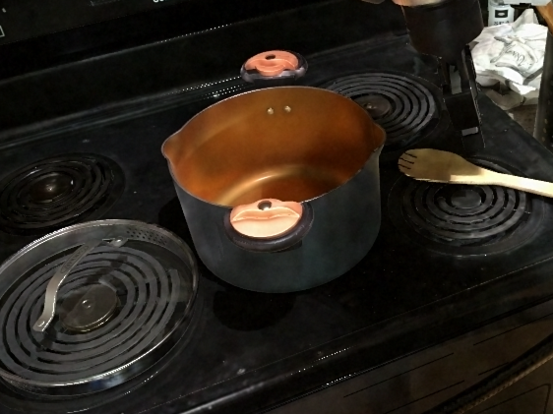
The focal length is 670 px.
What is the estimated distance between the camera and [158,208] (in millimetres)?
867

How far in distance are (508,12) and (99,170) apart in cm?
71.6

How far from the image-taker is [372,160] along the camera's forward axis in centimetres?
67.6

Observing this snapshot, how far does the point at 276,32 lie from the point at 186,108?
0.184 m

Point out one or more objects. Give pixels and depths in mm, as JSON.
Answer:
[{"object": "pot", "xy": [294, 205], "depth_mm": 599}, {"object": "glass lid", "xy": [138, 285], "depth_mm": 695}]

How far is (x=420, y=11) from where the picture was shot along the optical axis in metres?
0.622

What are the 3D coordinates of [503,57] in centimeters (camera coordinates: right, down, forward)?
(36.5, -24.1, 104.2)

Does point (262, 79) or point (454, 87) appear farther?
point (262, 79)

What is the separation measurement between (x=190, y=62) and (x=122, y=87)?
0.107m

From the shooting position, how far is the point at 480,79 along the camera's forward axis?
3.366ft

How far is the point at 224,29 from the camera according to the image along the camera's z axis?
3.377 ft

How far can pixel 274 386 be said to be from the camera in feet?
2.085

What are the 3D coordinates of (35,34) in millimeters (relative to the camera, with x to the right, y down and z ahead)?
(-317, -229, 933)

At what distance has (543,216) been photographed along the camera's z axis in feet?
2.459

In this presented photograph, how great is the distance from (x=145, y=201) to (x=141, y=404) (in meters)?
0.311

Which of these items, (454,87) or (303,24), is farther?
(303,24)

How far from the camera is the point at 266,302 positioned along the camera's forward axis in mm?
718
